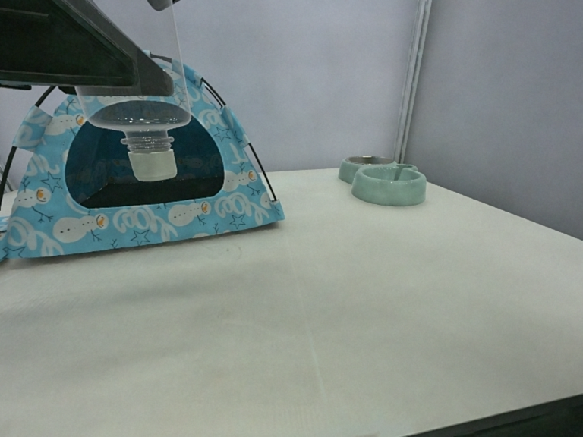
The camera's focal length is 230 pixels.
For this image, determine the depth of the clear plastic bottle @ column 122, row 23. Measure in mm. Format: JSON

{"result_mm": 111}

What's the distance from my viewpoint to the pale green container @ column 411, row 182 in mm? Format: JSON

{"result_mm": 461}

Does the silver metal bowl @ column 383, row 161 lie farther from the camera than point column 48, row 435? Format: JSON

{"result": true}

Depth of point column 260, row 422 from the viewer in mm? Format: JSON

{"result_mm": 147}

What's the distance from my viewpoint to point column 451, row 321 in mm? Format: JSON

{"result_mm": 214}

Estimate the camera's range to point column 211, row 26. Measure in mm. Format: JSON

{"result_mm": 611}

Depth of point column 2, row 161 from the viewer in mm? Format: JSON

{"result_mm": 655}

